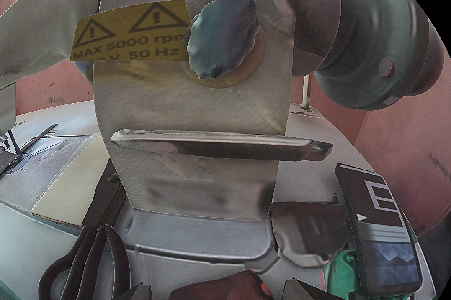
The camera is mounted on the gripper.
the mobile phone at (374, 219) offset from fingertips (millimeters):
153 right; 28 up; 24 forward
gripper line-up move for the point at (116, 164) (millimeters):
72 left; 80 up
lateral and vertical end effector move to the dark cloth at (320, 232) (millimeters):
89 right; 24 up
gripper tip distance to the large black scissors at (108, 199) (millimeters):
121
alignment offset from the tool axis to the point at (31, 74) (millimeters):
176 left; 168 up
the flat strip at (0, 173) lateral side relative to the gripper:
left
jaw tip to the point at (182, 166) distance (millimeters):
86
